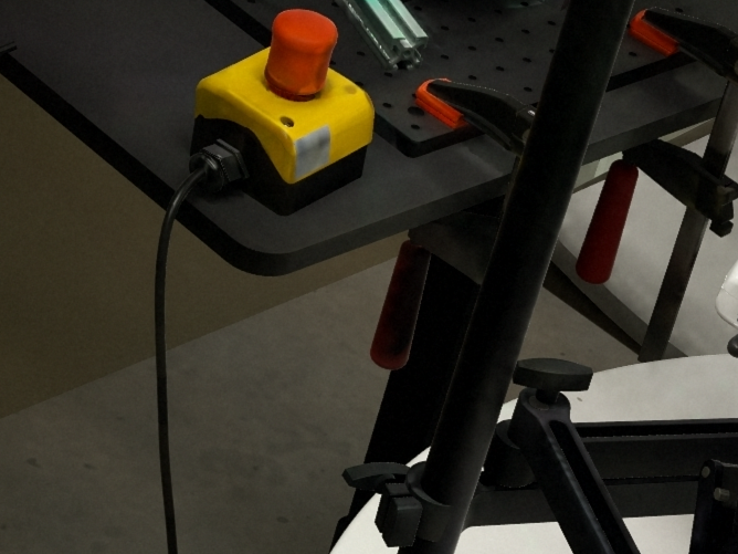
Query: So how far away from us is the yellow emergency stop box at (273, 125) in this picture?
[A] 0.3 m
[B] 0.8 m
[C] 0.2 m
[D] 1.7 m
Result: [D]
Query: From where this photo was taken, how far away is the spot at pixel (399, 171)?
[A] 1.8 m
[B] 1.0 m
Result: [A]
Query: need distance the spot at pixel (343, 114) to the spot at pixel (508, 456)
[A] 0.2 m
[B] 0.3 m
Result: [B]
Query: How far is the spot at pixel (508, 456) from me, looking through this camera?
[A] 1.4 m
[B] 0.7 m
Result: [A]
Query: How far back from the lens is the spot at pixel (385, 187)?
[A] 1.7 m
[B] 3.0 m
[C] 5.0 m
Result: [A]
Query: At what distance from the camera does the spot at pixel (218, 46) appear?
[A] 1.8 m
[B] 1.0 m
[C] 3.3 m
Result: [A]
